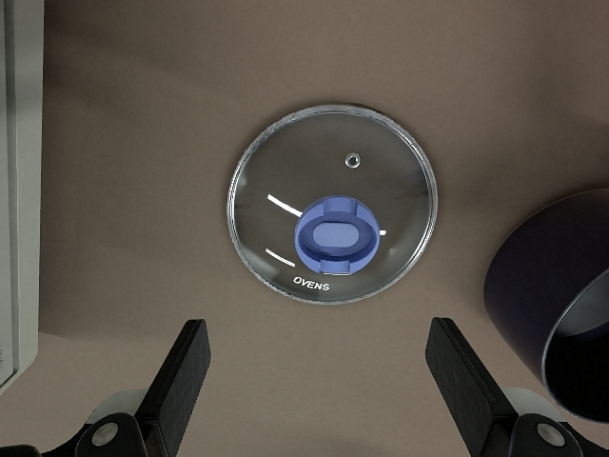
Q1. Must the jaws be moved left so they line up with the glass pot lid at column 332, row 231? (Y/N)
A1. N.

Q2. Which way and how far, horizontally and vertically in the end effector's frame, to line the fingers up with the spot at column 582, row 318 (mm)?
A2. In the gripper frame, pointing the fingers straight at the spot at column 582, row 318 calls for a shift of 266 millimeters right and 109 millimeters down.

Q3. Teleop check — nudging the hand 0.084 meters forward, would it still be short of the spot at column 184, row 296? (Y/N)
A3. Y.

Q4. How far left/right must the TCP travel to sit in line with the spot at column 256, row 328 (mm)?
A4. 54 millimeters left, more or less.

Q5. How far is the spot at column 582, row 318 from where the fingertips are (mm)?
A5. Something like 314 millimeters.

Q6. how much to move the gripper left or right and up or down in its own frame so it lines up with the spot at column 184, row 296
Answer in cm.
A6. Move the gripper 12.0 centimeters left and 8.6 centimeters down.

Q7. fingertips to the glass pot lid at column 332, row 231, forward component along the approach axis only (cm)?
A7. Something like 8.9 centimeters.

